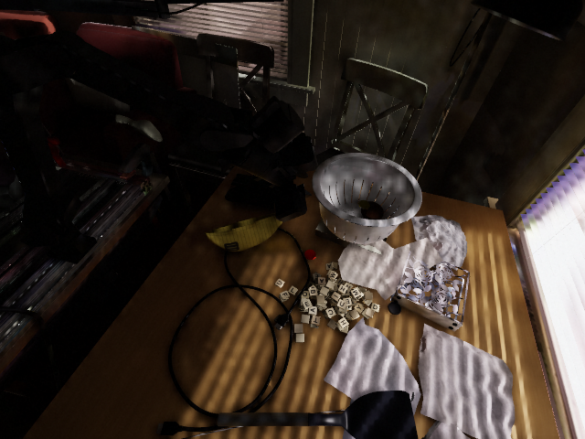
depth of the white cloth at (370, 366) (cm) = 56.0
the surface at (323, 287) → the white cloth at (370, 366) length (cm) = 19.1
measured depth of the yellow pencil case at (236, 240) (cm) = 71.9
the yellow pencil case at (236, 240)–the silver colander at (349, 226) distance (cm) = 29.0
front-most of the chair at (263, 52), the silver colander at (349, 226) = silver colander
farther one between the white napkin at (476, 397) and the surface at (237, 43) = surface at (237, 43)
the surface at (27, 306) depth (cm) = 54.6
lens-to-surface at (305, 26) distance (cm) = 129.8
